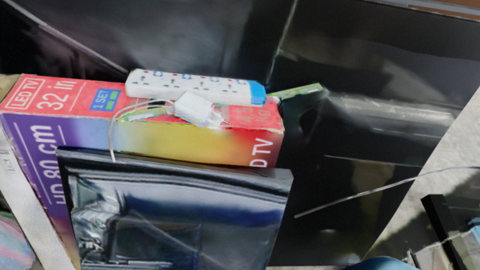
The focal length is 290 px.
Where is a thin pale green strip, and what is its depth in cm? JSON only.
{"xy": [147, 113], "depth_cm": 53.2}
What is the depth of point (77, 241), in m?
0.608
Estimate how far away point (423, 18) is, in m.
0.626
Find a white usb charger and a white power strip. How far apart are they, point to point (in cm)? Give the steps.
White usb charger: at (199, 109), depth ≈ 52.2 cm
White power strip: at (159, 88), depth ≈ 55.5 cm
Gap in the image plane ≈ 9.2 cm
Depth gap = 55.5 - 52.2 = 3.3 cm
Straight-line distance = √(gap in the image plane² + depth gap²) = √(9.2² + 3.3²) = 9.8 cm
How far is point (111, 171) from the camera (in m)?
0.544
